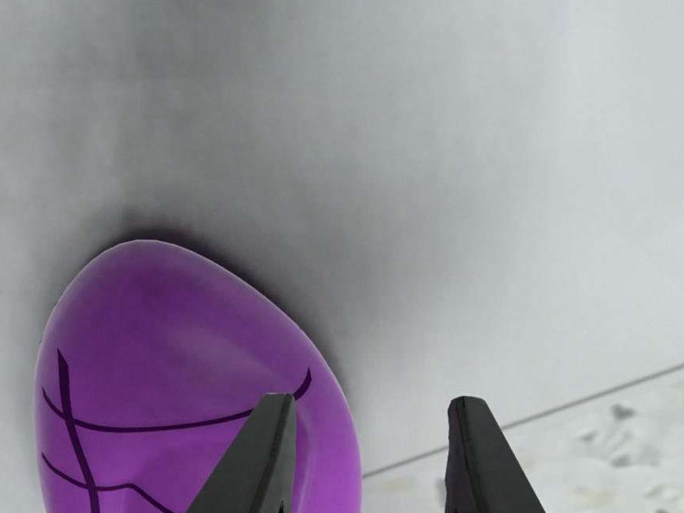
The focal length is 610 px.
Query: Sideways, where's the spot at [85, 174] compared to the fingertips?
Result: left: 8.4 centimetres
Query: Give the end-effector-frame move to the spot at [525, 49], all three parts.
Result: right: 3.7 centimetres, up: 3.2 centimetres and forward: 8.6 centimetres
